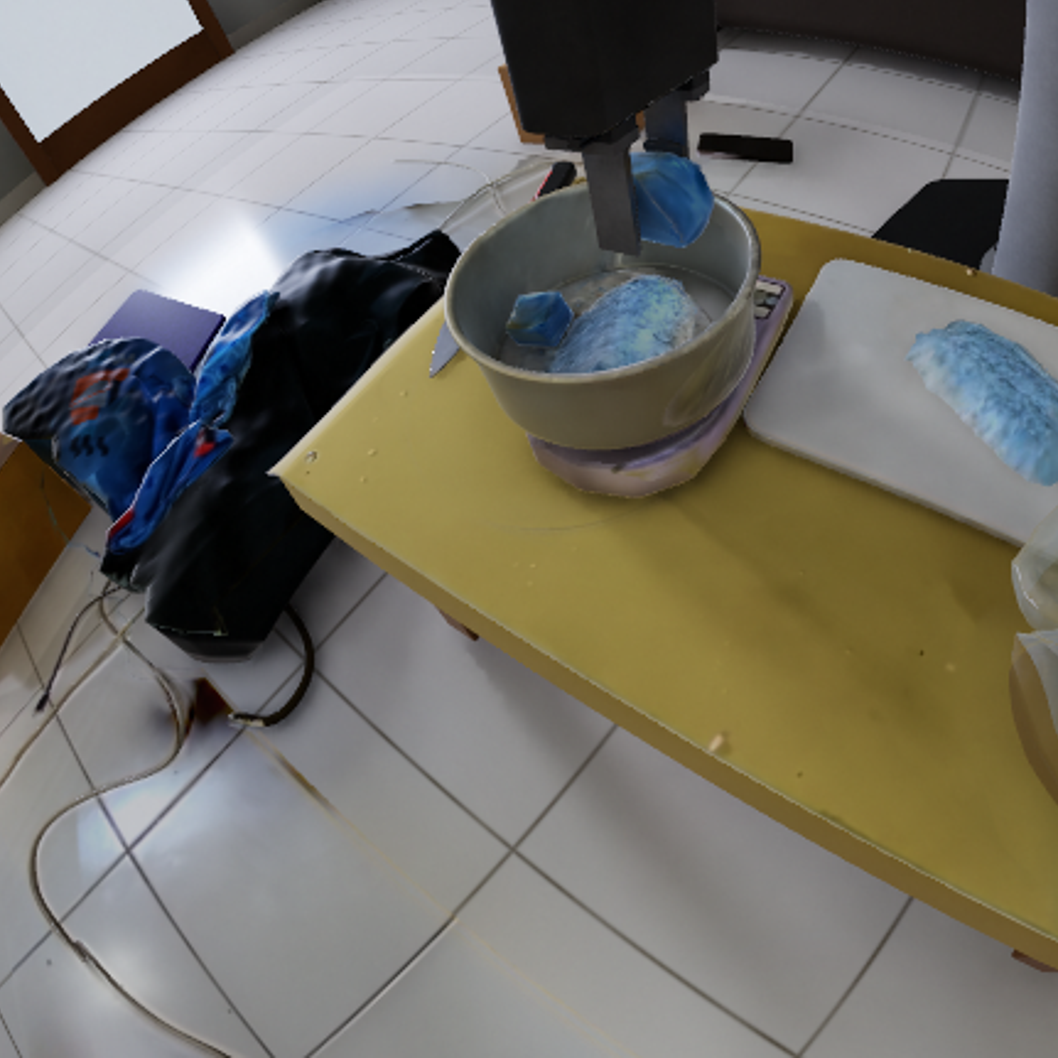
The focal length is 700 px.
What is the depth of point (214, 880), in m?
0.588
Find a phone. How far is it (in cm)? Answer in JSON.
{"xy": [715, 143], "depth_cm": 105.5}
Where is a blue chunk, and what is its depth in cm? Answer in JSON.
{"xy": [556, 317], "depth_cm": 46.6}
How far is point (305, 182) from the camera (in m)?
1.483
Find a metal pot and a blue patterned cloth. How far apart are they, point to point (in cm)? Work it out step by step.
Metal pot: at (511, 258), depth ≈ 48.1 cm
Blue patterned cloth: at (173, 420), depth ≈ 84.2 cm
Gap in the image plane ≈ 40.5 cm
Depth gap = 84.2 − 48.1 = 36.1 cm
Distance = √(gap in the image plane² + depth gap²) = √(40.5² + 36.1²) = 54.3 cm
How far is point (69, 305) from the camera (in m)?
1.563
